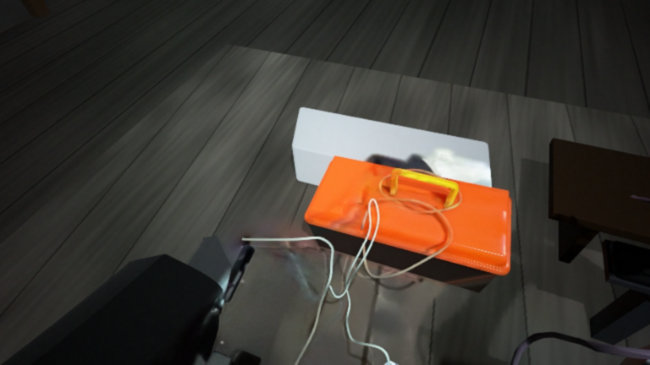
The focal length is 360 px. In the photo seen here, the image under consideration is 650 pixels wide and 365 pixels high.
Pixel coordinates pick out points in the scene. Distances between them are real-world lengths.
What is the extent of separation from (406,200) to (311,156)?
1.020 feet

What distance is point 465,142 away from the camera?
96.1 centimetres

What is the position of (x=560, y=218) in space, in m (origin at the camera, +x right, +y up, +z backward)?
(0.499, -0.076, -0.767)

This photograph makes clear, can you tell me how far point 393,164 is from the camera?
0.92 meters

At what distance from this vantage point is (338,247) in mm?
900

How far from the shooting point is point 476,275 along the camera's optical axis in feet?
2.52

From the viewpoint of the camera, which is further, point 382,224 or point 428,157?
point 428,157

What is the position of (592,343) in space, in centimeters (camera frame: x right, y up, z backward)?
(21.0, -12.7, -28.5)

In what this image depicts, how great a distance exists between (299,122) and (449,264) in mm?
558

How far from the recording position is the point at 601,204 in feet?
2.53

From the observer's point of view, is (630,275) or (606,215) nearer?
(630,275)

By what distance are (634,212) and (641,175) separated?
125mm

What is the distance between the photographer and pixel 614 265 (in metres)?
0.59

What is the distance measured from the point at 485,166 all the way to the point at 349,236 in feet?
1.27

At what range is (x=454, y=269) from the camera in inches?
30.60

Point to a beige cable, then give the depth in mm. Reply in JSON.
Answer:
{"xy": [424, 211], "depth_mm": 771}

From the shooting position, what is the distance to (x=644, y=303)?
0.62 meters

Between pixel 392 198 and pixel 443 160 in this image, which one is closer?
pixel 392 198
